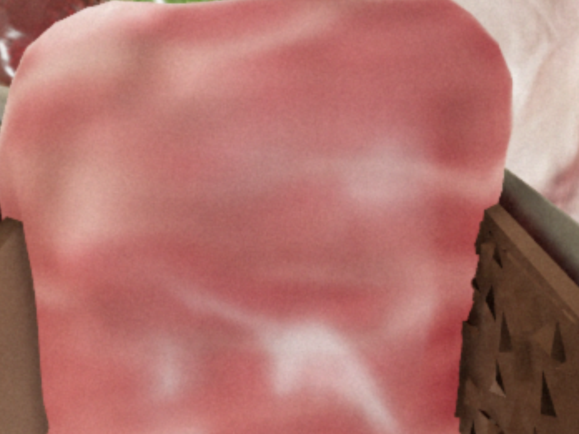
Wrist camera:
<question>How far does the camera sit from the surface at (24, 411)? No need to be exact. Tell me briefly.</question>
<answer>The depth of the surface at (24, 411) is 6 cm.</answer>
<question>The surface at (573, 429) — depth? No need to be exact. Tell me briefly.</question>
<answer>Looking through the camera, the surface at (573, 429) is about 5 cm away.</answer>
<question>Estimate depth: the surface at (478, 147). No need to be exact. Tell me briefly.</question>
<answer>The estimated depth of the surface at (478, 147) from the camera is 6 cm.</answer>
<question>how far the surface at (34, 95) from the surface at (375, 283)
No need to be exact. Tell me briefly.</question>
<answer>Going straight from the surface at (34, 95) to the surface at (375, 283) covers 4 cm.</answer>
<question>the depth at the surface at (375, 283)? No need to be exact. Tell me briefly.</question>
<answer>The depth of the surface at (375, 283) is 7 cm.</answer>
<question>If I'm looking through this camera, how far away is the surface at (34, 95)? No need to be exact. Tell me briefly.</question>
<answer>From where the picture was taken, the surface at (34, 95) is about 6 cm away.</answer>
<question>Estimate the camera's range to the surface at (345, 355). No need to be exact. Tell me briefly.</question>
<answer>The distance from the camera to the surface at (345, 355) is 7 cm.</answer>
